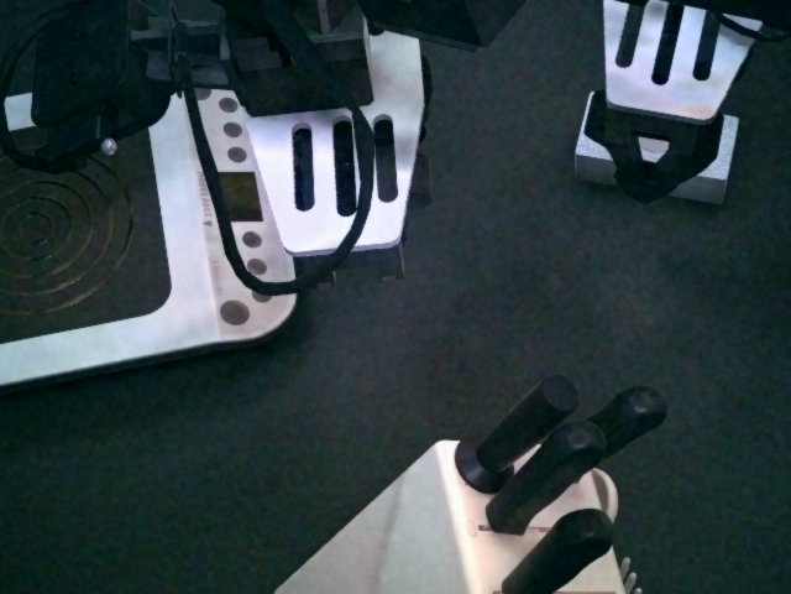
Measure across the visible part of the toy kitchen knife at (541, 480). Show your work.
Physical span ≈ 1.7 cm
Edges: (524, 464), (559, 496)
Apparent span = √((559 − 524)² + (496 − 464)²) = 47 px
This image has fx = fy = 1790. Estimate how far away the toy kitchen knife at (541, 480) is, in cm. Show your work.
Depth = focal length × physical span / apparent span = 1790 × 1.7 / 47 = 64.7 cm
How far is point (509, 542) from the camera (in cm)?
62.1
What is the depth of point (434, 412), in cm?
78.8
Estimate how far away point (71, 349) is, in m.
0.777
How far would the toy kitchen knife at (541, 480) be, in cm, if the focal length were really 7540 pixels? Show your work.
Depth = focal length × physical span / apparent span = 7540 × 1.7 / 47 = 272.7 cm
